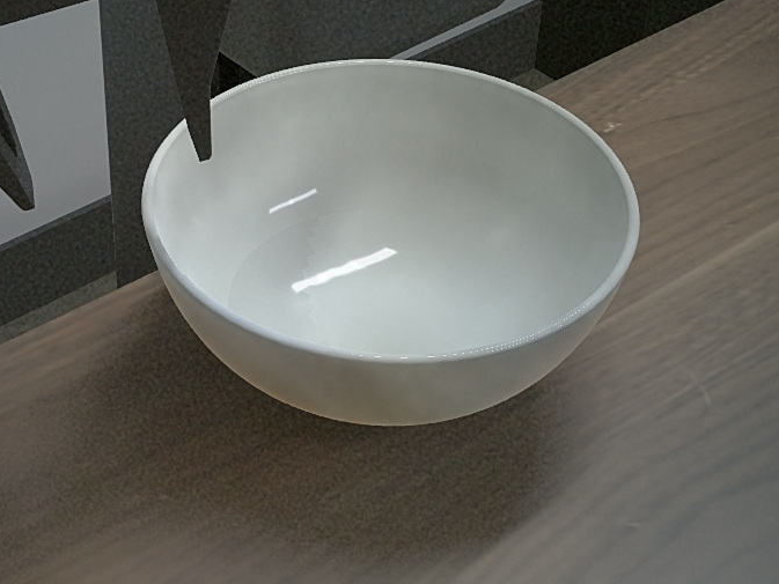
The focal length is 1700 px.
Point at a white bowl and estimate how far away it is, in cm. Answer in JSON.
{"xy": [490, 226], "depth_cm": 54.8}
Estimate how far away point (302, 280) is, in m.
0.55
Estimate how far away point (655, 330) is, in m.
0.54
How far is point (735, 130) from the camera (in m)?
0.62
